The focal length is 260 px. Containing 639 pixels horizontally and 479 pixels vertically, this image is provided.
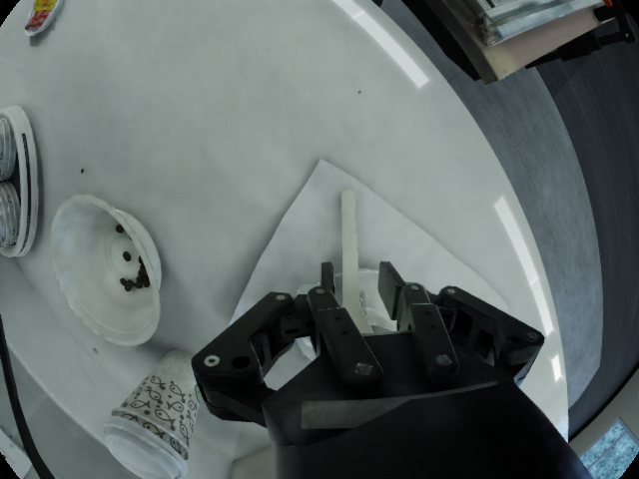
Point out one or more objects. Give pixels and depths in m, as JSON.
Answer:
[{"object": "white bowl", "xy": [84, 218], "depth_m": 0.193}, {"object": "cream spoon", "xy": [352, 279], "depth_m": 0.191}, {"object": "white round tray", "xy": [24, 188], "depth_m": 0.173}, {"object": "white cup lid", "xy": [118, 443], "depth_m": 0.136}, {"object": "paper cup", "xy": [169, 405], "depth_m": 0.187}]

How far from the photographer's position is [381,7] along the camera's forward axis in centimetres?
82.5

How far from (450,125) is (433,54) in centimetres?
106.4

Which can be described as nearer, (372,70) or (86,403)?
(372,70)

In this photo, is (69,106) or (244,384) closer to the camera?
(244,384)

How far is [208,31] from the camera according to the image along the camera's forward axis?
0.172m

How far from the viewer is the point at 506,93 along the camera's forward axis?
36.48 inches

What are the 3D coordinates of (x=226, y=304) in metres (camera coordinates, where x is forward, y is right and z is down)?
(0.249, -0.094, 0.066)

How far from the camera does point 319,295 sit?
11.9cm

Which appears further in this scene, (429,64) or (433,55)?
(433,55)

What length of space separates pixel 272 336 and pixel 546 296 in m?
0.358

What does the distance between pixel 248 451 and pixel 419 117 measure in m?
0.528

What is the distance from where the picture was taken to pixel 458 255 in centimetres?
23.8

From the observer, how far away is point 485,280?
9.72 inches

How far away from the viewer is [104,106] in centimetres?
18.5

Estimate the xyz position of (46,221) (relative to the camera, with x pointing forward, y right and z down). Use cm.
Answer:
(21.7, -36.5, -2.5)

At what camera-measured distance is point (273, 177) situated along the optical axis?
214 mm

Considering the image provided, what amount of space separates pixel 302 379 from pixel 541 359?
18.19 inches
